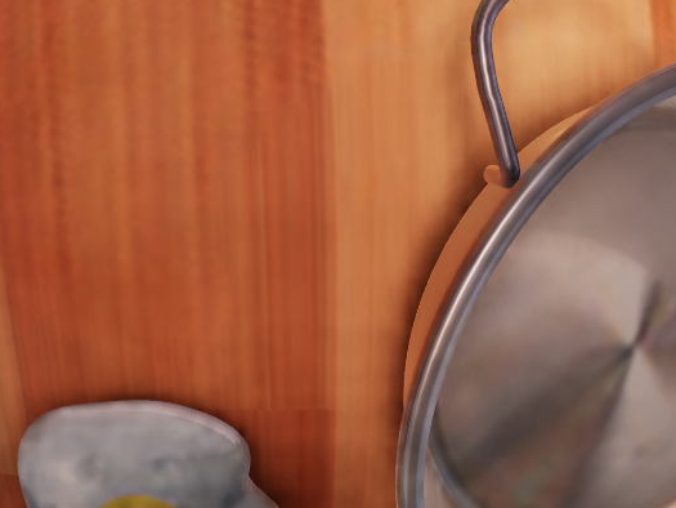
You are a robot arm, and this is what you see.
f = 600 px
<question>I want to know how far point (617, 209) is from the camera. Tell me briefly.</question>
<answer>In camera coordinates, point (617, 209) has a depth of 9.5 centimeters.</answer>
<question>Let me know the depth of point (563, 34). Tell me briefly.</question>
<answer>In this image, the depth of point (563, 34) is roughly 9.1 centimeters.</answer>
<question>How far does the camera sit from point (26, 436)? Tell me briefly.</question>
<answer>Point (26, 436) lies at roughly 9.6 centimeters from the camera.</answer>
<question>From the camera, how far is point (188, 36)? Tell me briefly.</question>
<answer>The distance between the lens and point (188, 36) is 8.8 centimeters.</answer>
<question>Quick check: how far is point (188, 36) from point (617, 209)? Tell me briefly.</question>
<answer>As the crow flies, point (188, 36) to point (617, 209) is 7.6 centimeters.</answer>
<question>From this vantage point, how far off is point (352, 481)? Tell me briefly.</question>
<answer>Point (352, 481) has a depth from the camera of 10.6 centimeters.</answer>
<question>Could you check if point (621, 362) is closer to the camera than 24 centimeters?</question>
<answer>Yes.</answer>
